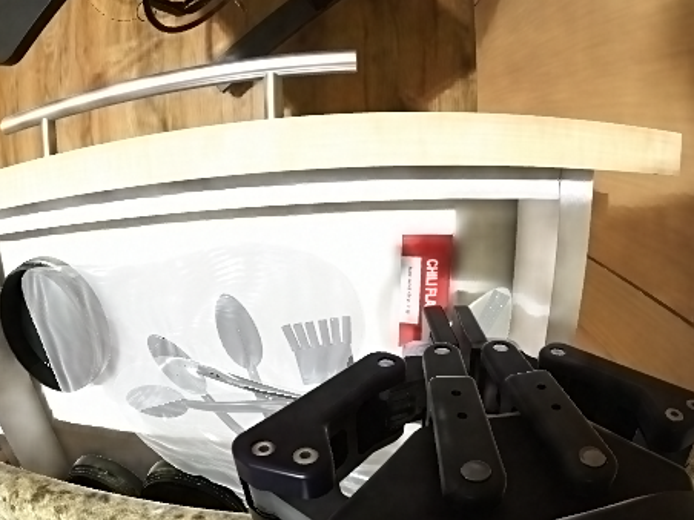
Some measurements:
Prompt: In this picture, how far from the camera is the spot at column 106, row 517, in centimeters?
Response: About 15.8cm.

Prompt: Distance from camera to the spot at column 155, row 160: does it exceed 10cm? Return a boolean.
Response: true

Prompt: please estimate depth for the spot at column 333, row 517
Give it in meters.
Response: 0.067m from the camera.

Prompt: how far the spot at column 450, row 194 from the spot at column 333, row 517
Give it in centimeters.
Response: 13.2cm or so.

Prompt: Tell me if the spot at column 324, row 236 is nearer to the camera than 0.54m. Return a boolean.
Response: true

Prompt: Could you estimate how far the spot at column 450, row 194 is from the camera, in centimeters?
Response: Somewhere near 16.5cm.

